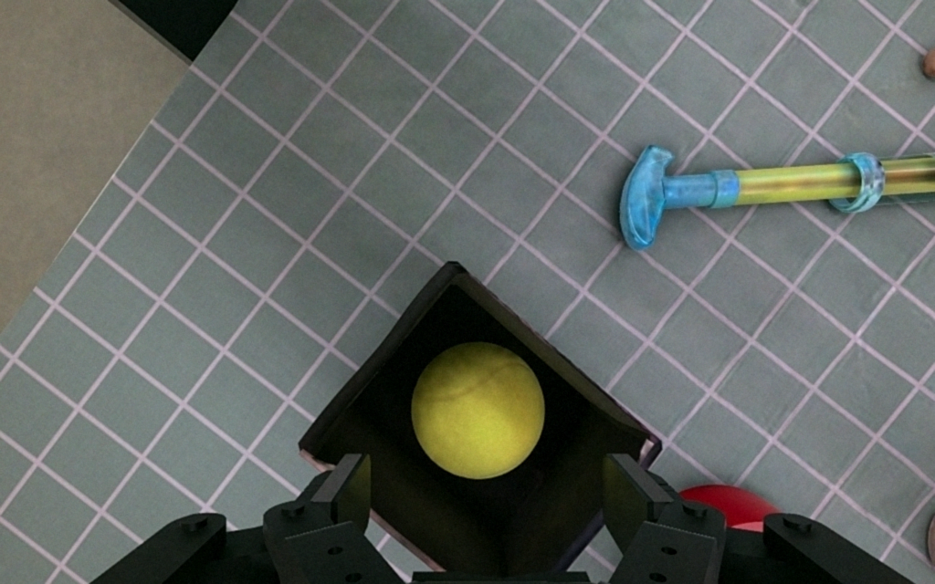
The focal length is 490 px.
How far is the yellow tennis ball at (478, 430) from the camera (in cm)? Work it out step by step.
True size: about 6.4 cm
Endpoints: (478, 342), (478, 479)
Apparent size = 479 - 342 = 137 px
Depth = focal length * true size / apparent size = 490 * 6.4 / 137 = 22.9 cm
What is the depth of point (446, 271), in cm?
18.8
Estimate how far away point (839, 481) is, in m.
0.286
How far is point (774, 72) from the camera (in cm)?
28.4
